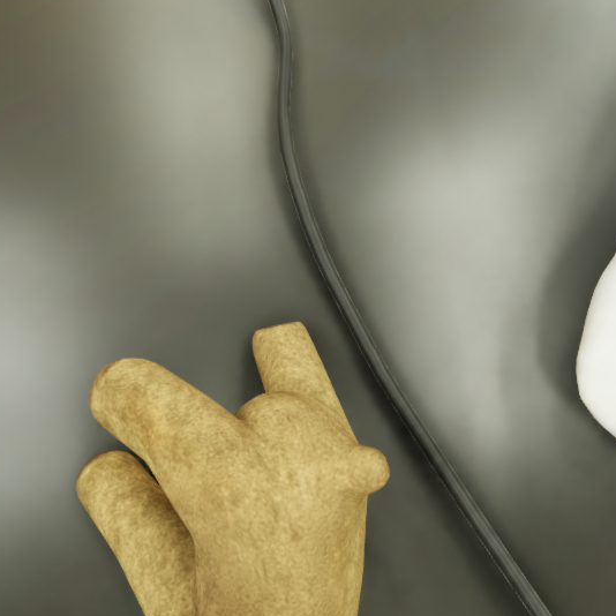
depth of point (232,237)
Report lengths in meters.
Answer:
The camera is separated from point (232,237) by 0.193 meters.
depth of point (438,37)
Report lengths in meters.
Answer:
The camera is separated from point (438,37) by 0.223 meters.
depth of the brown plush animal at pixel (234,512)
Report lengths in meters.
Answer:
The camera is separated from the brown plush animal at pixel (234,512) by 0.090 meters.
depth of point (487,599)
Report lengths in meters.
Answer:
The camera is separated from point (487,599) by 0.163 meters.
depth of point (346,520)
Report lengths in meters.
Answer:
The camera is separated from point (346,520) by 0.099 meters.
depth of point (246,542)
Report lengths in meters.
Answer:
The camera is separated from point (246,542) by 0.090 meters.
